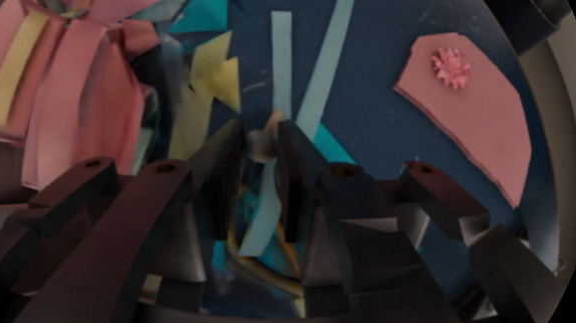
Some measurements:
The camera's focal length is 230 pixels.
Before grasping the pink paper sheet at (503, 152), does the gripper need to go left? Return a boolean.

false

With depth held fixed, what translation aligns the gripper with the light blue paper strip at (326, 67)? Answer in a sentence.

The offset is 5.2 centimetres to the right and 3.9 centimetres up.

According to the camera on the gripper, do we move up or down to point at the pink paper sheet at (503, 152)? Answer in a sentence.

That's a move down.

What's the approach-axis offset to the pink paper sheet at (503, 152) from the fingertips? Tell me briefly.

Around 3.8 centimetres forward.

